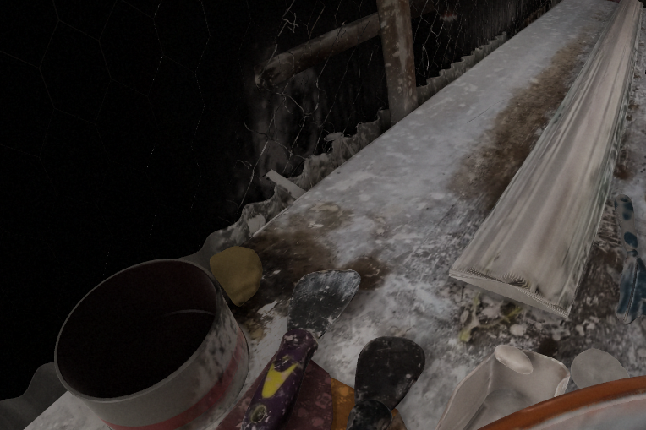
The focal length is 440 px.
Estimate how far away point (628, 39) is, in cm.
108.0
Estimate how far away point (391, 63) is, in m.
0.78
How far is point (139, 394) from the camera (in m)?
0.29
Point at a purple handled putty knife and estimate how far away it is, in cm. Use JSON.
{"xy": [311, 299], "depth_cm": 44.3}
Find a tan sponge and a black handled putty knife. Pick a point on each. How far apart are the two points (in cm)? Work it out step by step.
Tan sponge: pixel (235, 268), depth ≈ 45.9 cm
Black handled putty knife: pixel (374, 404), depth ≈ 32.5 cm
Offset in the image plane ≈ 16.6 cm
Depth offset = 45.9 - 32.5 = 13.4 cm
Straight-line distance = √(offset in the image plane² + depth offset²) = √(16.6² + 13.4²) = 21.3 cm
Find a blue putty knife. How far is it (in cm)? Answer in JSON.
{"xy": [635, 276], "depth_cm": 39.4}
